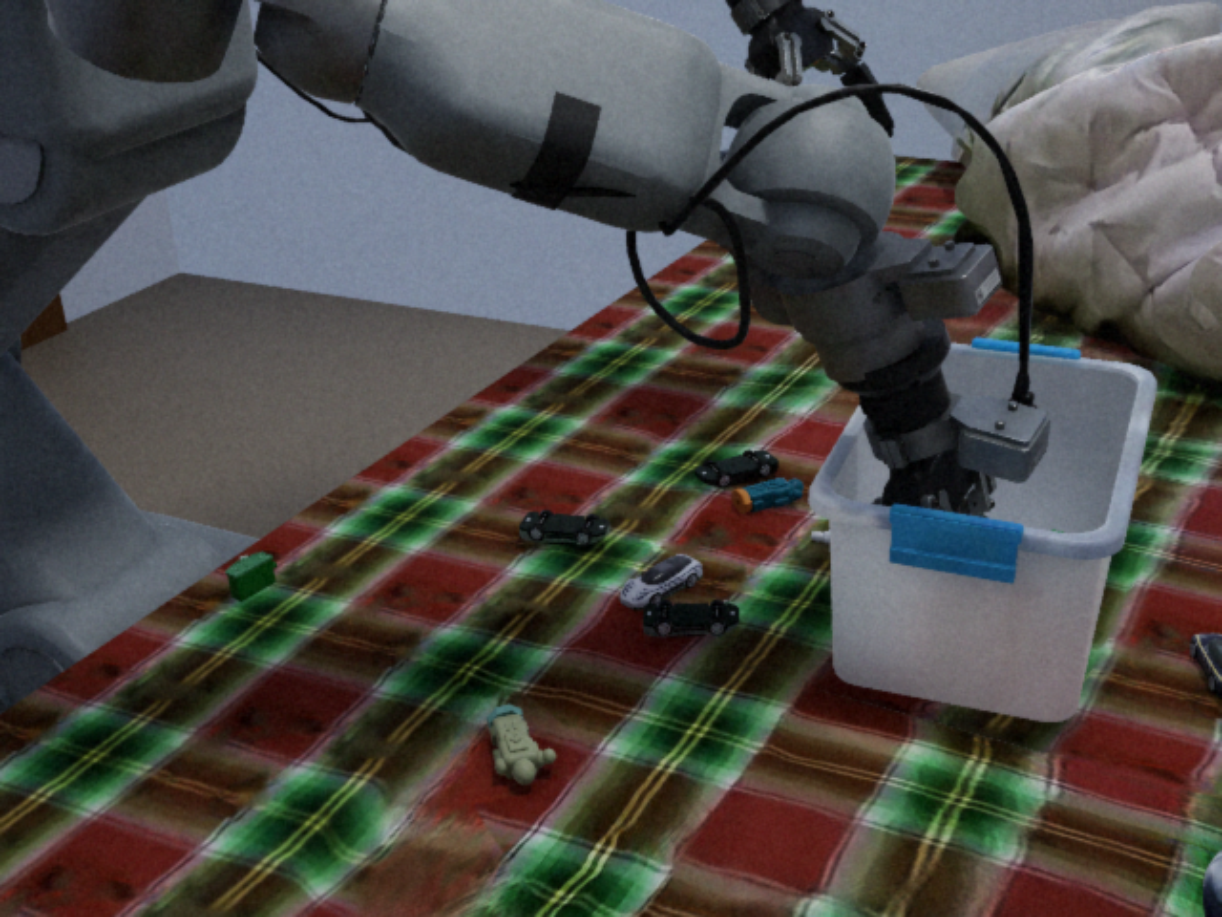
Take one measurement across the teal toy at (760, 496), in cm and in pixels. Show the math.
Real span ≈ 5.5 cm
Edges: (733, 503), (803, 486)
Span in pixels = √((803 − 733)² + (503 − 486)²) = 72 px
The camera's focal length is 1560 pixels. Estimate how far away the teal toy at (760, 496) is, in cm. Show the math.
Distance = focal length × real span / span in pixels = 1560 × 5.5 / 72 = 119.2 cm
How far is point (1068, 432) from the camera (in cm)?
107.2
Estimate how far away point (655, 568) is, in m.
1.05
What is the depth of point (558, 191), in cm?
80.8
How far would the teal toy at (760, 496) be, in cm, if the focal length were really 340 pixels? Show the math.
Distance = focal length × real span / span in pixels = 340 × 5.5 / 72 = 26.0 cm
